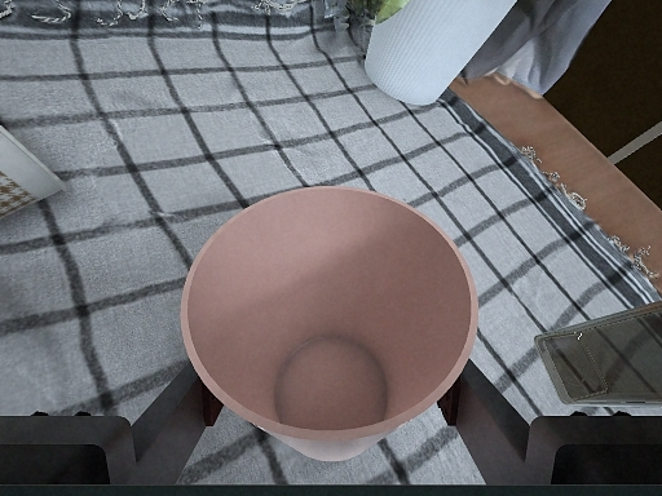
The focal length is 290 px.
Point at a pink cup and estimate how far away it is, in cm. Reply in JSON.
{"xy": [382, 341], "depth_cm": 14.9}
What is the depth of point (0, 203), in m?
0.16
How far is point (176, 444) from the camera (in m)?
0.07
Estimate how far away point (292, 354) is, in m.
0.17
